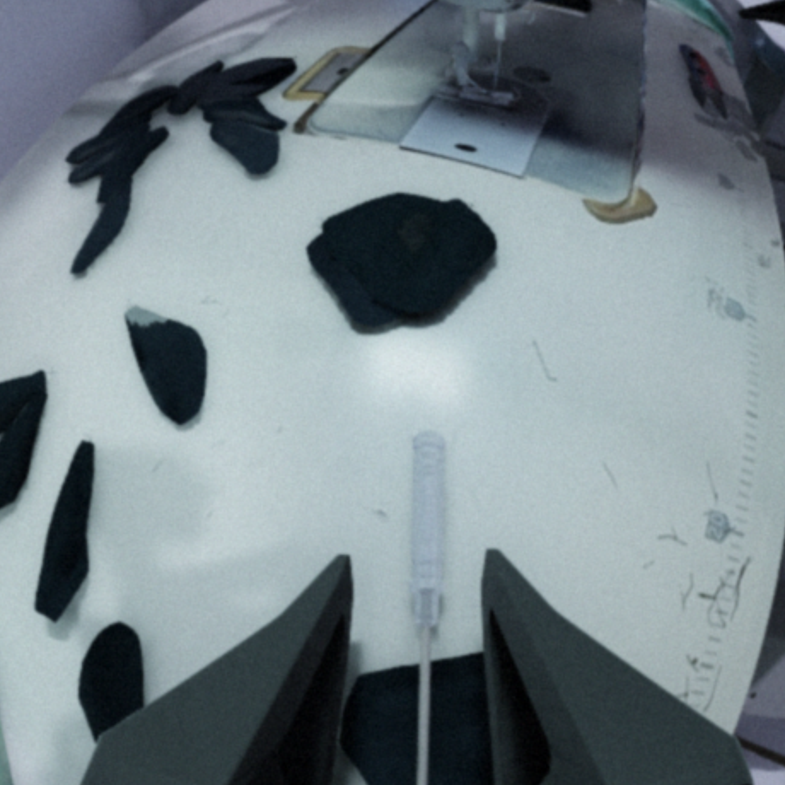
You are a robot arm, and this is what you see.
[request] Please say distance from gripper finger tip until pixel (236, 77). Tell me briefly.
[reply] The distance separating pixel (236, 77) from the fingertips is 30.2 centimetres.
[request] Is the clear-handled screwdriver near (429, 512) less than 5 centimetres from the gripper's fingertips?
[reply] yep
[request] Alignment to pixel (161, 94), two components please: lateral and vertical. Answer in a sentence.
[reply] The planar move that aligns the end effector with pixel (161, 94) is 17.7 centimetres to the left and 18.5 centimetres up.
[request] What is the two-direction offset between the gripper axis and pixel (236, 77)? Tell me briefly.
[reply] Move 11.7 centimetres to the left and 18.3 centimetres up.
